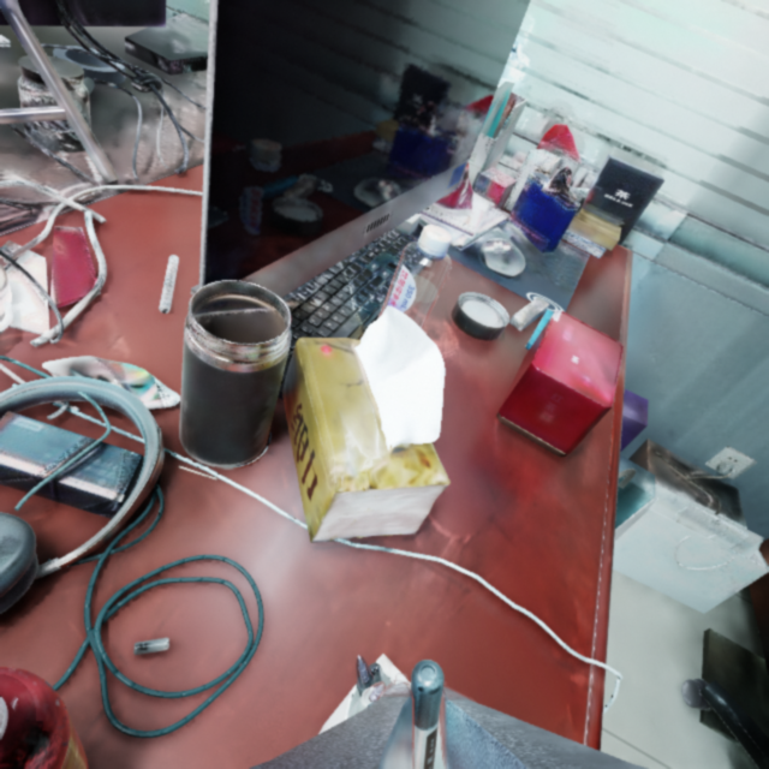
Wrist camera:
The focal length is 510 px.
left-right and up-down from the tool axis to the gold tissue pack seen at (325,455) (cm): left 5.8 and up 3.9
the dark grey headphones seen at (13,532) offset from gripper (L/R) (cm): left 24.9
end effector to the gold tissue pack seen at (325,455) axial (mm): 249
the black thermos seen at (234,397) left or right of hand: left
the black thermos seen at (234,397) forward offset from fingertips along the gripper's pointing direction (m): 0.243
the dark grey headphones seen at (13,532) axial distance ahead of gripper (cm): 17.6
